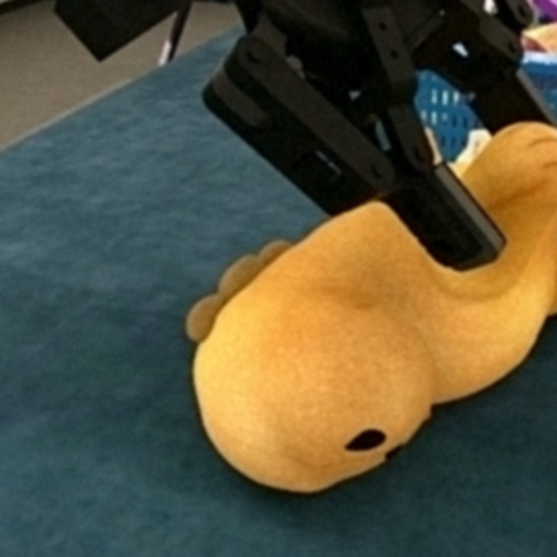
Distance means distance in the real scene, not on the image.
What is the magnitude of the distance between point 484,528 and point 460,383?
0.06m

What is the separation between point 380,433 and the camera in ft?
0.69

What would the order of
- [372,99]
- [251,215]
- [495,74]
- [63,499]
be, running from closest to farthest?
[372,99]
[495,74]
[63,499]
[251,215]

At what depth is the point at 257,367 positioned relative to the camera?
0.22 meters

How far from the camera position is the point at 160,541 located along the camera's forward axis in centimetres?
23.5

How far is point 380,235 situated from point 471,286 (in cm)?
4.7

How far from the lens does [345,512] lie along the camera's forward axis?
241mm

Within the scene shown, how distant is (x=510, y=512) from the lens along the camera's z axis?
0.24 m

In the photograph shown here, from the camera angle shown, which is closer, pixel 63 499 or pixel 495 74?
pixel 495 74

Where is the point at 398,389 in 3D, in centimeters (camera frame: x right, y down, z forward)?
(4.2, 4.0, 21.0)

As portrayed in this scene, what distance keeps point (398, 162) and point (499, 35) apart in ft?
0.24

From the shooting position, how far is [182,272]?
0.39 meters

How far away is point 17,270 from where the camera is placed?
40.9 centimetres

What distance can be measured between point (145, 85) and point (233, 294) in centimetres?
51.6

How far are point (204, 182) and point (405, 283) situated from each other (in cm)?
28.0

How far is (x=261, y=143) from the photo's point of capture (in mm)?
186

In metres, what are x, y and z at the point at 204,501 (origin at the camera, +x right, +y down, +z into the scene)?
(-0.032, 0.095, 0.250)

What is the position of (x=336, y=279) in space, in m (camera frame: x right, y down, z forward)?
(0.023, 0.001, 0.249)

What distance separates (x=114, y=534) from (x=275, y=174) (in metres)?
0.33

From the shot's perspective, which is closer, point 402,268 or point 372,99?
point 372,99

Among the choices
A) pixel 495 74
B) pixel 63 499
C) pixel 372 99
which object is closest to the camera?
pixel 372 99

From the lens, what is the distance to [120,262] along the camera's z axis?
1.338 feet
